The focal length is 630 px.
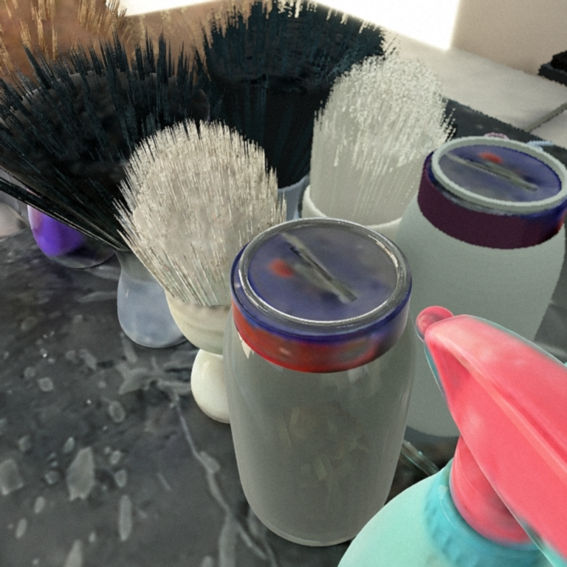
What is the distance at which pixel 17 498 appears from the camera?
0.319 m

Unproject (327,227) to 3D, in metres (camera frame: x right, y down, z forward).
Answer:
(0.017, -0.022, 0.245)

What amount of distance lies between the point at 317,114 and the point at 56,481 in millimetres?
226

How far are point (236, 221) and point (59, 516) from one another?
179 millimetres

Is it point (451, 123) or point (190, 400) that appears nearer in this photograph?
point (451, 123)

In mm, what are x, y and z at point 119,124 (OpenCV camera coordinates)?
(-71, -69, 274)

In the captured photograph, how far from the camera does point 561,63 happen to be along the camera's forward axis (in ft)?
0.592

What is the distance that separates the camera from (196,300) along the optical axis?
277 millimetres

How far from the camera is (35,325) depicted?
409mm

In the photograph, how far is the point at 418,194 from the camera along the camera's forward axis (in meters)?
0.246

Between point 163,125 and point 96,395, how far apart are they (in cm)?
16.9

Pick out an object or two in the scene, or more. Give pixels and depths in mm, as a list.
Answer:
- white brush (185, 255): 251 mm

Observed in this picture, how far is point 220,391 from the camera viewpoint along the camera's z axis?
333 millimetres

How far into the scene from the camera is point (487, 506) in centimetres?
14.0

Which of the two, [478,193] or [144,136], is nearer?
[478,193]

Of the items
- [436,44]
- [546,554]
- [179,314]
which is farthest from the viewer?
[179,314]

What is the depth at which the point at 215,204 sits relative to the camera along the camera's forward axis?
24.5cm

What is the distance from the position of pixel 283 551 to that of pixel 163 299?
15.4cm
